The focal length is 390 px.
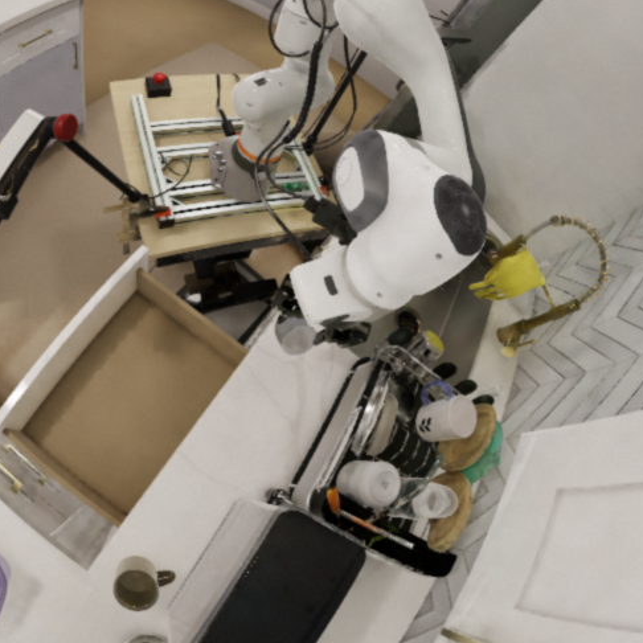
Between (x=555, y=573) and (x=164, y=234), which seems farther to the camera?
(x=164, y=234)

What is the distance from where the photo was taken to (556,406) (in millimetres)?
801

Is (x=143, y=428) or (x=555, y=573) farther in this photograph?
(x=143, y=428)

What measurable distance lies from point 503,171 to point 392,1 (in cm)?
92.2

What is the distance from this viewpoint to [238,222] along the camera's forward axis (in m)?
1.018

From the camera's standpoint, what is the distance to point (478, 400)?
0.771m

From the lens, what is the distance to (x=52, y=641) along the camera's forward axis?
0.377 meters

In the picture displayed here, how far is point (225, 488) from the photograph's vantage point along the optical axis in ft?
2.010

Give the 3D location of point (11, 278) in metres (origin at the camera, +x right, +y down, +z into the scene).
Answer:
(-1.347, -0.207, 1.304)

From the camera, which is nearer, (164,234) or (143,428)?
(143,428)

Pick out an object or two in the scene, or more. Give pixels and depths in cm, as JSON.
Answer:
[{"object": "yellow rubber glove", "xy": [511, 274], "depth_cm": 91.9}, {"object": "black lid", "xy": [248, 642], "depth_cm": 32.4}, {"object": "clear plastic container", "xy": [218, 553], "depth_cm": 48.1}]

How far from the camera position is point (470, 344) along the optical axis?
1065mm

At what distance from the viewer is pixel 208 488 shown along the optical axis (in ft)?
1.969

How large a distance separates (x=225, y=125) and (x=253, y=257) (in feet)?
2.940

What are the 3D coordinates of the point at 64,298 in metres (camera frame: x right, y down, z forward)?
(-1.090, -0.109, 1.394)

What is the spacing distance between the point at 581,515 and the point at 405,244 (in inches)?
12.38

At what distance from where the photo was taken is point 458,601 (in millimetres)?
326

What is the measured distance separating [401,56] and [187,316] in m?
0.663
